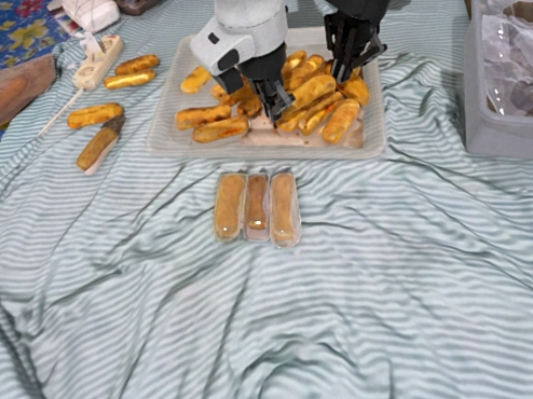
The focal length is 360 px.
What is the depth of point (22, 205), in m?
0.693
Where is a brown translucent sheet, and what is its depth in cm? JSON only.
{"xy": [10, 84], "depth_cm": 87.8}
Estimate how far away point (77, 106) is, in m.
0.850
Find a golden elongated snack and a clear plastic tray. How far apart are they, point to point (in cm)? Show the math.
Golden elongated snack: pixel (237, 126), depth ≈ 70.4 cm
Clear plastic tray: pixel (182, 146), depth ≈ 73.0 cm
Offset across the image ≈ 11.8 cm
Depth offset = 73.0 - 70.4 = 2.6 cm
Distance = sqrt(offset across the image^2 + depth offset^2) = sqrt(11.8^2 + 2.6^2) = 12.1 cm
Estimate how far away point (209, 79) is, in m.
0.831
